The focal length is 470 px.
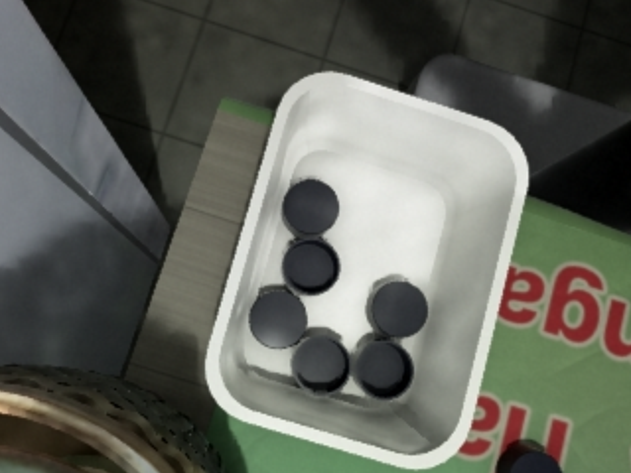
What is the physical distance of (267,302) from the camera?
31.2 cm

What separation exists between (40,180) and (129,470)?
34.1cm

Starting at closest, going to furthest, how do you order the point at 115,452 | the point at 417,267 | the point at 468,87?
1. the point at 115,452
2. the point at 417,267
3. the point at 468,87

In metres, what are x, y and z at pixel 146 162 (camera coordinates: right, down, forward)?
(-0.394, -0.161, 1.067)

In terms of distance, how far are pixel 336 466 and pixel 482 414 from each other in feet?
0.369

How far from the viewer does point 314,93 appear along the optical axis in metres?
0.303

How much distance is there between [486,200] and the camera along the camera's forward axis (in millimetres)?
328

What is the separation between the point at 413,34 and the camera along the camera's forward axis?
1235 mm

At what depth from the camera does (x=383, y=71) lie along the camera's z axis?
1.203 meters

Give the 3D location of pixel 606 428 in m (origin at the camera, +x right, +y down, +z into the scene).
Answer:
(0.211, 0.144, 0.355)

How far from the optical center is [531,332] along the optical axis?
0.361 m

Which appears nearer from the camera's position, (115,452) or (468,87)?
(115,452)

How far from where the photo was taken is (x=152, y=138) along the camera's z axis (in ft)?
3.545

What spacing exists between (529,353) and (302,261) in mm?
182

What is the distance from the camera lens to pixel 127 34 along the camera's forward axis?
112.2cm

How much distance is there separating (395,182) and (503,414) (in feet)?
0.616

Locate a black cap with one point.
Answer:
(381, 379)
